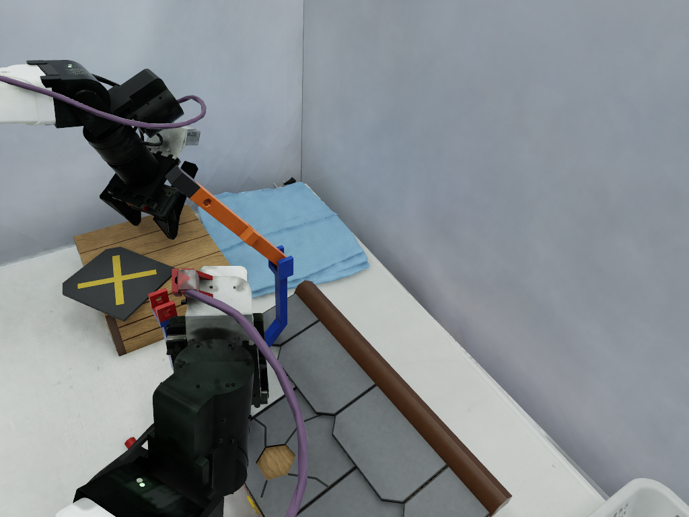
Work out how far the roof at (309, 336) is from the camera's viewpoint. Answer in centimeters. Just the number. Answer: 68.6
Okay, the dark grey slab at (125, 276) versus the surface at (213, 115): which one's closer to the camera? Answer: dark grey slab at (125, 276)
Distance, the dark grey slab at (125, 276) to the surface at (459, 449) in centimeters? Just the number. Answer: 55.4
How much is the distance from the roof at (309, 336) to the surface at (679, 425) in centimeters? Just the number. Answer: 46.2
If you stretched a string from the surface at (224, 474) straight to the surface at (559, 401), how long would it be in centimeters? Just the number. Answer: 57.1
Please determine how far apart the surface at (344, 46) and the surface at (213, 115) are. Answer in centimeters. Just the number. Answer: 30.9
